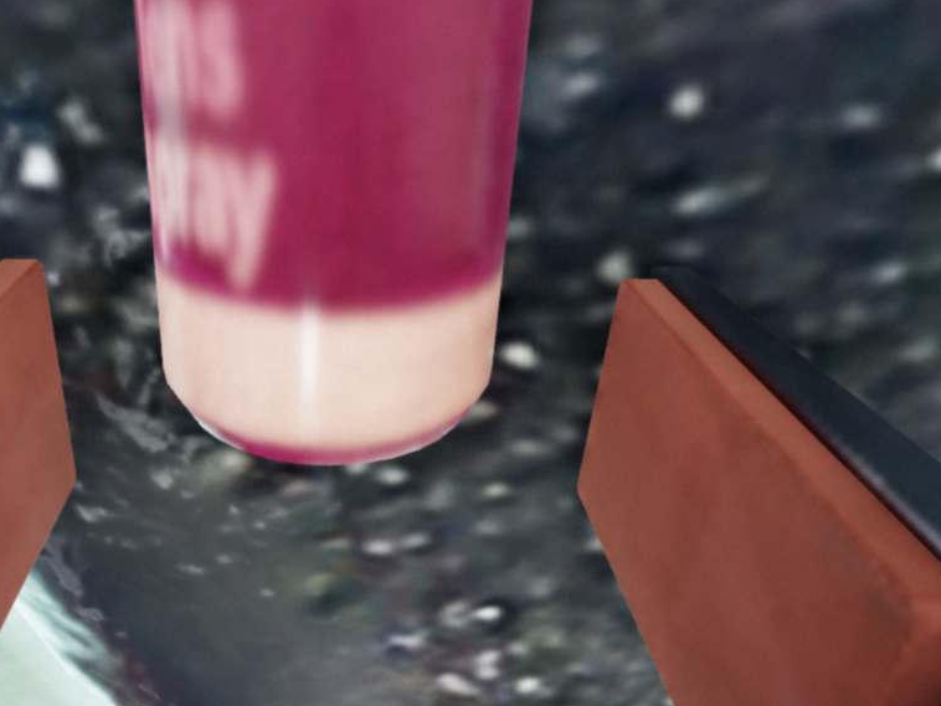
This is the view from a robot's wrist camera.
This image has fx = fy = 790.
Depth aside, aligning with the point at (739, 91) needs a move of 41 mm right and 24 mm up.
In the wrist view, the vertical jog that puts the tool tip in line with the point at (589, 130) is 20 mm up.
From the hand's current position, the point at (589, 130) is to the right.
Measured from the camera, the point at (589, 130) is 81 mm away.
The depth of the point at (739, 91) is 80 mm.
